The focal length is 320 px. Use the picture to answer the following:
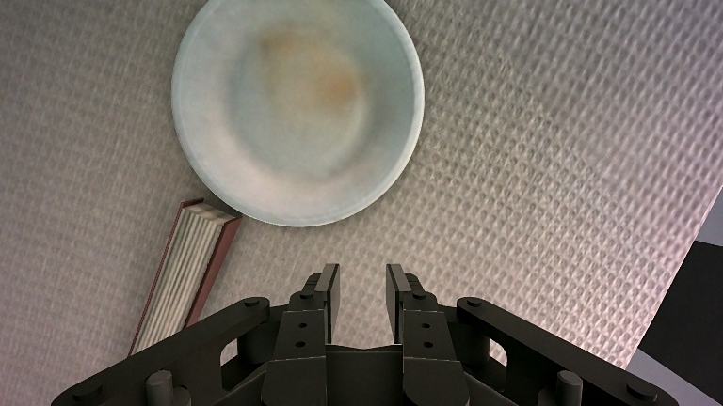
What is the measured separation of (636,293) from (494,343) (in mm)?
118

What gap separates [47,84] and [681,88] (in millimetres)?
462

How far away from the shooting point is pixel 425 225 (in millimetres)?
246

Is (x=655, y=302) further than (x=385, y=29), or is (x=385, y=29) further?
(x=655, y=302)

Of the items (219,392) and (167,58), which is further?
(167,58)

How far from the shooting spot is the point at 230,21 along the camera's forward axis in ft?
0.699

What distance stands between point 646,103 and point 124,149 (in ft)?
1.274

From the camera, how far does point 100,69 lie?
231 millimetres

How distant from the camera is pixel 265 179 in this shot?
9.24 inches

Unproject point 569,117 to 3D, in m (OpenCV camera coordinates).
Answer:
(0.153, -0.064, 0.235)

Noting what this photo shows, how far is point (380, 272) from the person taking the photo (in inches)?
9.86

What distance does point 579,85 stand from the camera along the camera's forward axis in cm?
23.2

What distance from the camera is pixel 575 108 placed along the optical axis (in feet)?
0.767

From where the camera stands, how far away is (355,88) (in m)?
0.230

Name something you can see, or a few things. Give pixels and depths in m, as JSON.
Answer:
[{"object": "white plate", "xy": [240, 106], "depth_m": 0.232}, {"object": "folding fan", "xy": [204, 223], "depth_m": 0.216}]

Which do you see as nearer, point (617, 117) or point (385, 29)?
point (385, 29)

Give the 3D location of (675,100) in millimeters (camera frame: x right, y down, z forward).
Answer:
(230, -75, 233)

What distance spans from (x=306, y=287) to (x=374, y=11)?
17.9cm
